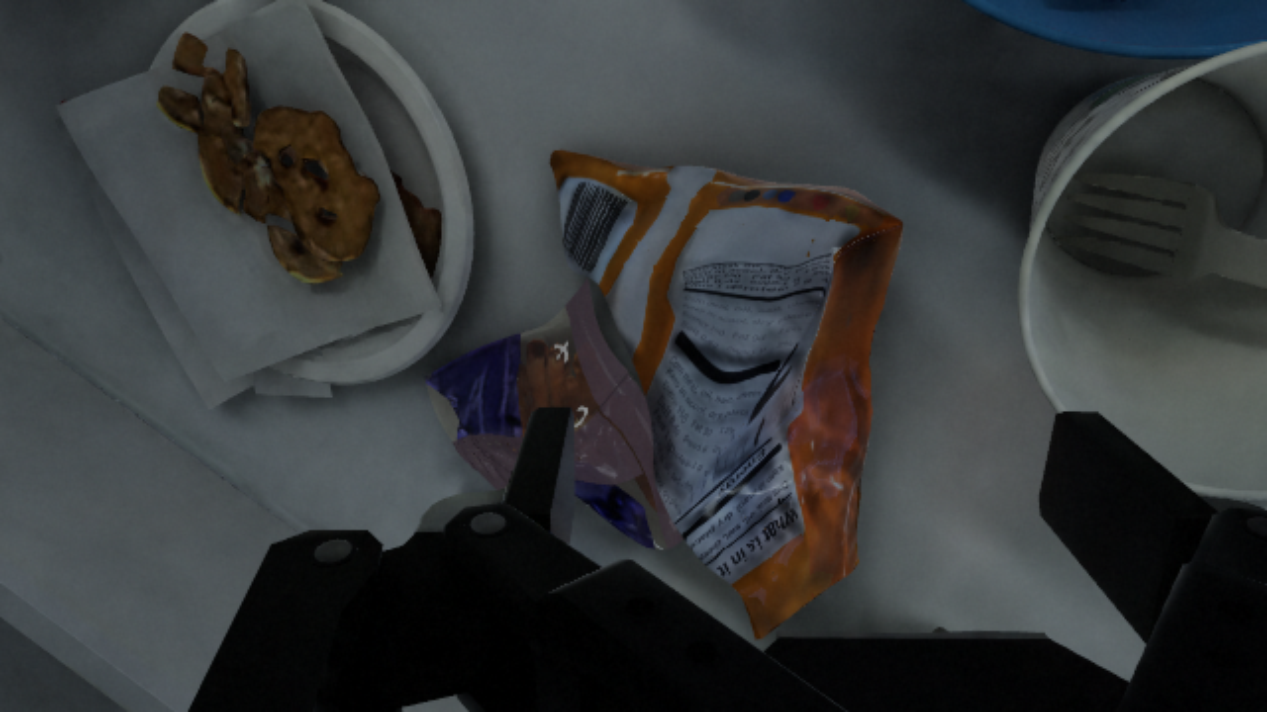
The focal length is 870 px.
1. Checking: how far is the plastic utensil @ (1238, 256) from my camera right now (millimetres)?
201 millimetres.
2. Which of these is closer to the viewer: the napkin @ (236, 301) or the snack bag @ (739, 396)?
The snack bag.
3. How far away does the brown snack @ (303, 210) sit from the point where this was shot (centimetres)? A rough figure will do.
33 centimetres.
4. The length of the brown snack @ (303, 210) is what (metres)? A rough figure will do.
0.06 metres.
